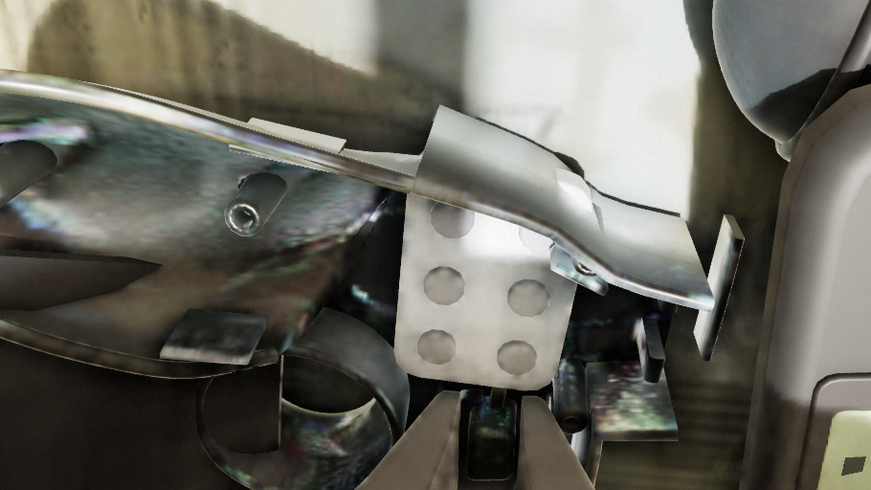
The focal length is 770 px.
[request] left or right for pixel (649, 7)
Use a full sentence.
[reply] Relative to the end effector, pixel (649, 7) falls on the right.
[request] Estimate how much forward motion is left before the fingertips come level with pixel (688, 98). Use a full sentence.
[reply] In the gripper's forward direction, the gap from the tips to pixel (688, 98) measures 9 mm.
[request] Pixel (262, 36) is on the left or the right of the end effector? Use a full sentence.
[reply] To center on pixel (262, 36), the arm must translate left.
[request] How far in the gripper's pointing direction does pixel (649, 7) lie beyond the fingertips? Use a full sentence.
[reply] In the pointing direction, the distance still to close between the jaws and pixel (649, 7) is 9 mm.
